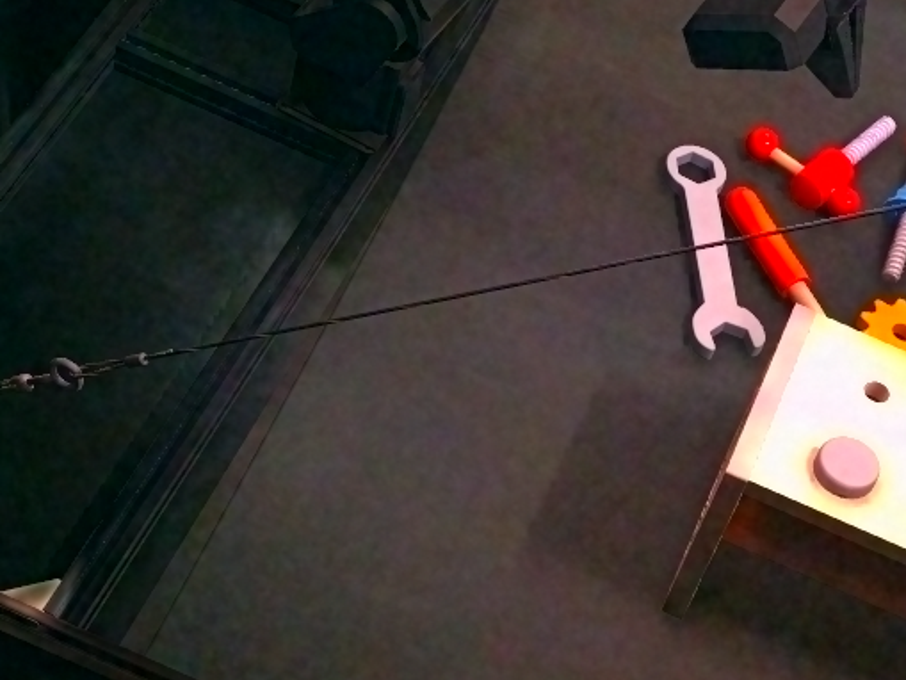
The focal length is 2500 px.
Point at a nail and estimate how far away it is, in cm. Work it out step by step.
Pixel: (851, 469)
Edge pixels: (817, 453), (875, 482)
Apparent size = sqrt((875 - 817)^2 + (482 - 453)^2) = 65 px
True size ≈ 3.3 cm
Distance from the camera = focal length * true size / apparent size = 2500 * 3.3 / 65 = 126.9 cm
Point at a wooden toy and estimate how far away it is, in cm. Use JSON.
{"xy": [760, 506], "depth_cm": 126.2}
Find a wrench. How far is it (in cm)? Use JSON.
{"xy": [716, 280], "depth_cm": 148.2}
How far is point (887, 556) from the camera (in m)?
1.253
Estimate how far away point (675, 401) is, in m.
1.431
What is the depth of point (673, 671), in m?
1.319
